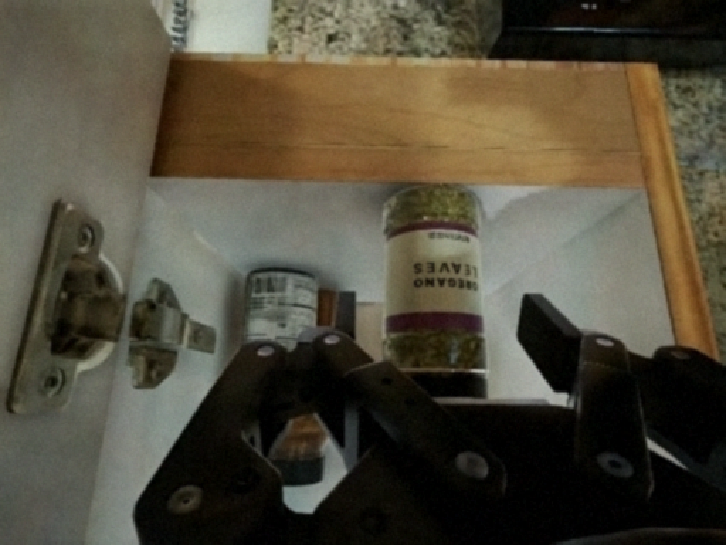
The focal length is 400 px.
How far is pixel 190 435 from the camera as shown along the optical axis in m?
0.082

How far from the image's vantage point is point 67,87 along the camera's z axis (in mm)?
123

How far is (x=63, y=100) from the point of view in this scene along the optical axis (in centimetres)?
12.1

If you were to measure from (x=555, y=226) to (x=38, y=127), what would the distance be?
0.740 feet

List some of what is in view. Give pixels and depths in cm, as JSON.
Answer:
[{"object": "oregano spice jar", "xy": [433, 287], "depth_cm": 16.4}]

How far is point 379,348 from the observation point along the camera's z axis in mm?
427

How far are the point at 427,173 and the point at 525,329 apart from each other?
78 millimetres

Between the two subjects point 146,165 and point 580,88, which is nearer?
point 146,165

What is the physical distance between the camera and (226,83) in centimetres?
18.9

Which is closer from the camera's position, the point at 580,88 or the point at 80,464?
the point at 80,464

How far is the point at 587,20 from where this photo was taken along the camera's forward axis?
46.1cm

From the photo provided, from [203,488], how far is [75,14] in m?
0.144

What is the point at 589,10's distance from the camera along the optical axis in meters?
0.462

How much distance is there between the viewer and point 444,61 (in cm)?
19.4

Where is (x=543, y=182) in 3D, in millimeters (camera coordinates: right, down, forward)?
(80, -40, 178)

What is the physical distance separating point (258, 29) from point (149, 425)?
56.0 centimetres

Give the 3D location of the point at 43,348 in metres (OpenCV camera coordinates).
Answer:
(-0.090, 0.021, 0.113)
